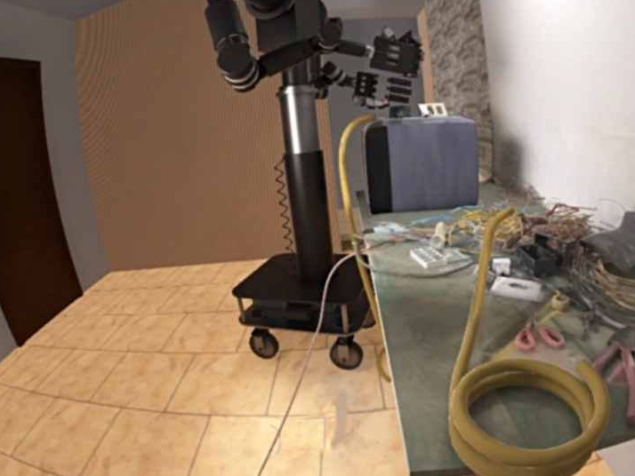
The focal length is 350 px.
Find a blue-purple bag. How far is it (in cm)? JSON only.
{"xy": [390, 156], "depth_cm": 128.4}
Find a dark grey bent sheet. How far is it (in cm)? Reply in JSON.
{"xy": [627, 254], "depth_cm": 62.8}
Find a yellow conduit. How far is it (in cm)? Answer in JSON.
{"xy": [552, 470], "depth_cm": 25.7}
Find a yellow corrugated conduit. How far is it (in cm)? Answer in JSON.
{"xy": [344, 187], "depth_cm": 126.4}
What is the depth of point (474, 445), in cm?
29.4
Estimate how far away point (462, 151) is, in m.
1.266
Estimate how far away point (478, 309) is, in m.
0.538
